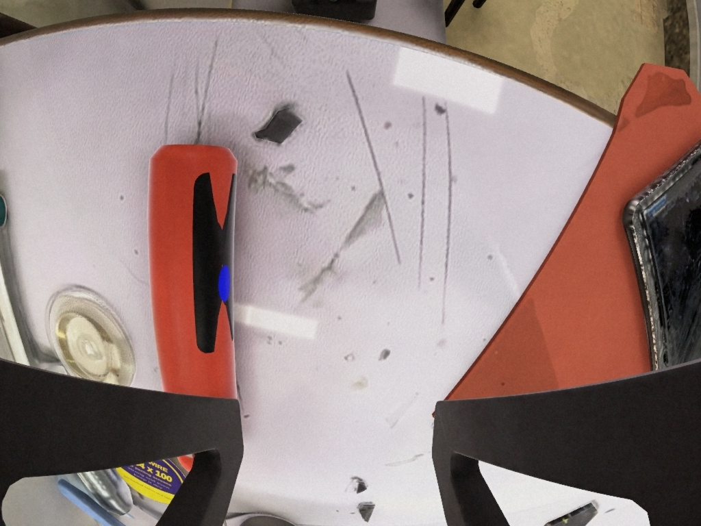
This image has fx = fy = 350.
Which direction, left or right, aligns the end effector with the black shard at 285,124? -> left
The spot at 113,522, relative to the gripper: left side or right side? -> left
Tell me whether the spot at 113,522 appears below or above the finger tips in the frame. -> below
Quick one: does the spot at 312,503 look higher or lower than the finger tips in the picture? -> lower
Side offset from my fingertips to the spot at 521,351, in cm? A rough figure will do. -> right 7 cm
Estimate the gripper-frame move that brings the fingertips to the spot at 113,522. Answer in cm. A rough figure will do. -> left 13 cm, down 11 cm and forward 6 cm
